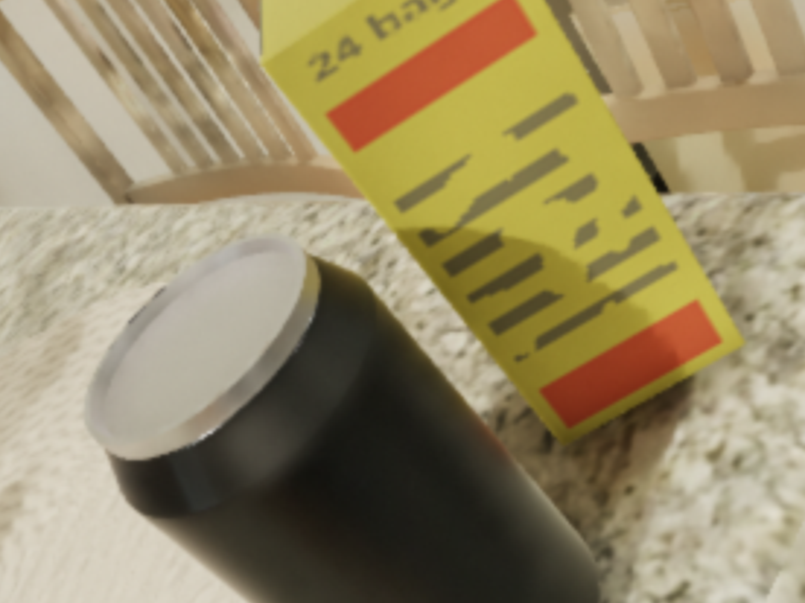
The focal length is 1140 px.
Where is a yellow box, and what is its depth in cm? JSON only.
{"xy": [471, 74], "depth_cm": 25.9}
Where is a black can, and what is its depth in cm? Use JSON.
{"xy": [287, 342], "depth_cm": 20.9}
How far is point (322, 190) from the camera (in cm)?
109.2
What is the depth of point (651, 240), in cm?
29.4
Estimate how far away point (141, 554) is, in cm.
40.3
